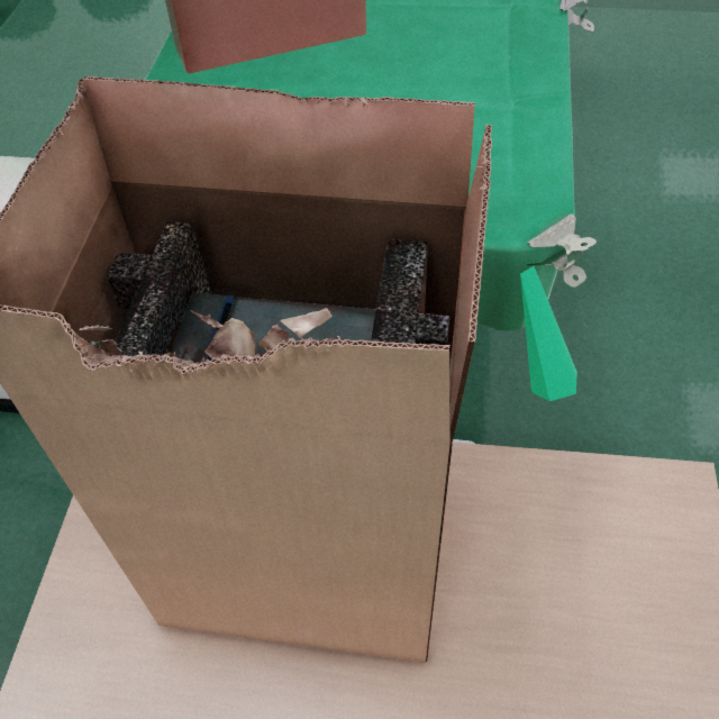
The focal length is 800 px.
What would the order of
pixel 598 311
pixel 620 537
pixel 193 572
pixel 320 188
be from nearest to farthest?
pixel 320 188 < pixel 193 572 < pixel 620 537 < pixel 598 311

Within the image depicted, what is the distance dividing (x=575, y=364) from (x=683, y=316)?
29.5 centimetres

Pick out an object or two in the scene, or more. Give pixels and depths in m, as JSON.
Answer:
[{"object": "silver bulldog clip", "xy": [555, 236], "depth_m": 0.911}, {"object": "brown open carton", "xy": [336, 448], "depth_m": 0.715}]

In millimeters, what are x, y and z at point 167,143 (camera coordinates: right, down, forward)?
(-204, -230, 847)

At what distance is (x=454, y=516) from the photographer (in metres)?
1.294

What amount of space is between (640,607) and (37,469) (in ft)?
3.791

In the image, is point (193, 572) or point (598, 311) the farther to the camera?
point (598, 311)

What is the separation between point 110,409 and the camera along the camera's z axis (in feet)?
2.357

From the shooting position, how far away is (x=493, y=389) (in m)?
1.688

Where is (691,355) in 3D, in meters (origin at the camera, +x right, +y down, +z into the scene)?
(0.721, -0.009, 1.728)

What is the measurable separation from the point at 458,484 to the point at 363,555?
470 millimetres

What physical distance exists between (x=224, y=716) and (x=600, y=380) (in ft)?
3.341

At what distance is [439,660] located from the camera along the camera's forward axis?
1.154 m

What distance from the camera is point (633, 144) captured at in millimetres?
2180

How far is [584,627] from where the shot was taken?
3.861ft

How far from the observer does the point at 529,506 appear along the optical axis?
1.301 m

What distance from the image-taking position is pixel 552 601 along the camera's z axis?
1.202m

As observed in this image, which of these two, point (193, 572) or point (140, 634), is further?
point (140, 634)
